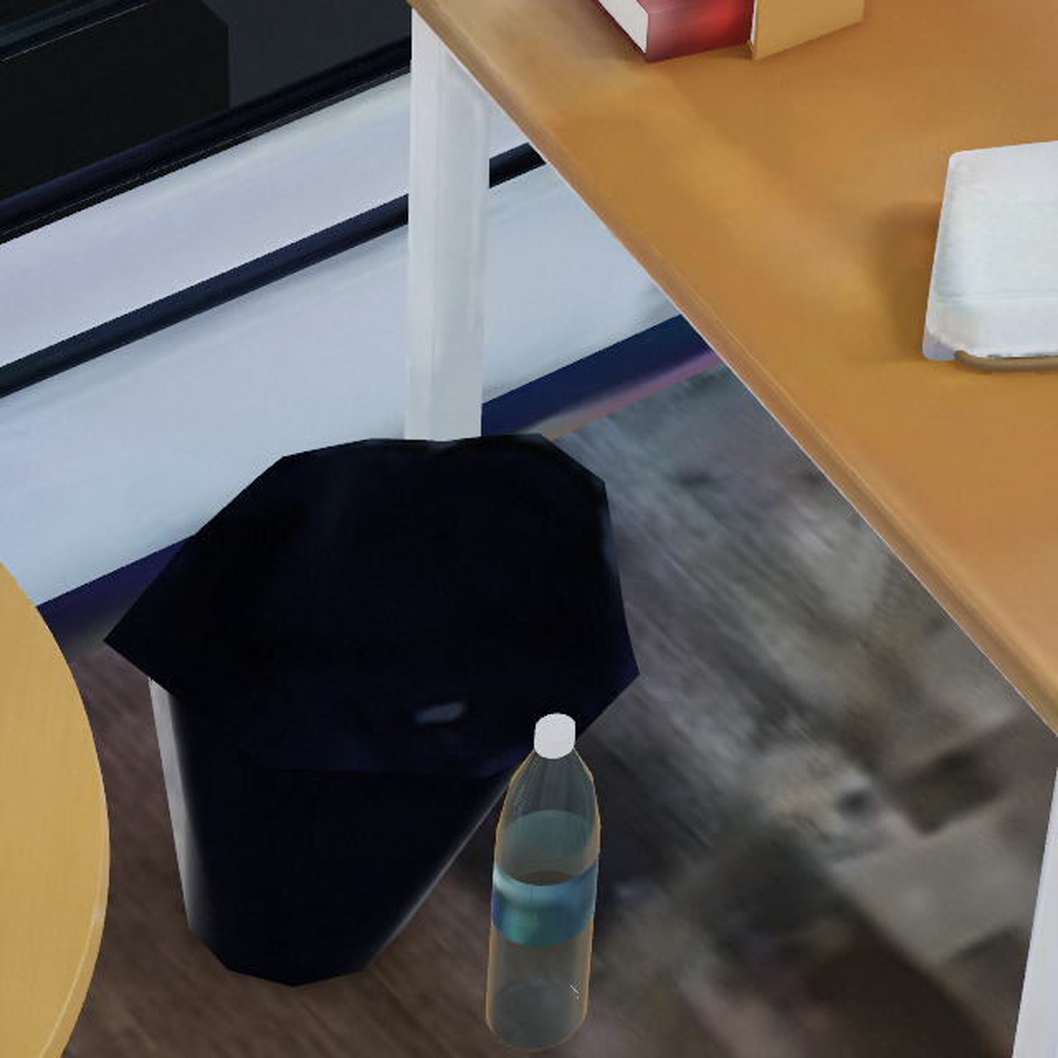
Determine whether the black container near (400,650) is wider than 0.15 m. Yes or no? yes
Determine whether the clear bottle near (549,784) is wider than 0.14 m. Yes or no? no
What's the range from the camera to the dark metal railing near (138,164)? I'd estimate 4.68 m.
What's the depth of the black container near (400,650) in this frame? Looks like 4.35 m.
